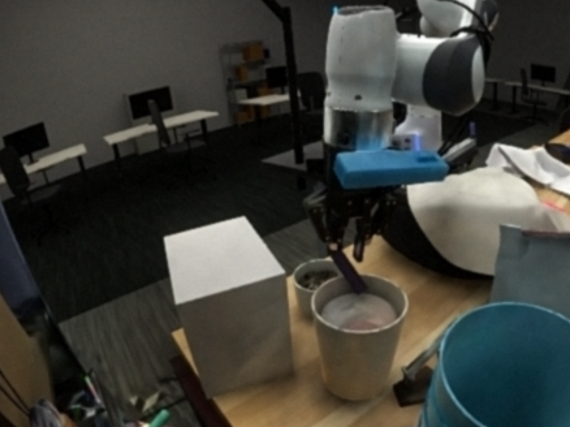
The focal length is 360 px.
length the white carton at (228, 340) please
A. 10.2 centimetres B. 21.1 centimetres C. 43.7 centimetres D. 90.4 centimetres

B.

Check whether the white carton at (228, 340) measures more than 20 centimetres from side to side.
A. Yes B. No

B.

Depth reading at the white carton at (228, 340)?
A. 145.9 centimetres B. 92.5 centimetres C. 58.6 centimetres D. 37.1 centimetres

D.

what is distance of the blue cup at (523, 359) to the camera
A. 22.8 centimetres B. 6.5 centimetres C. 9.9 centimetres D. 15.0 centimetres

D.

what's the real distance the blue cup at (523, 359) to the beige cup at (349, 354)
A. 85.6 centimetres B. 32.6 centimetres C. 52.8 centimetres D. 20.1 centimetres

D.

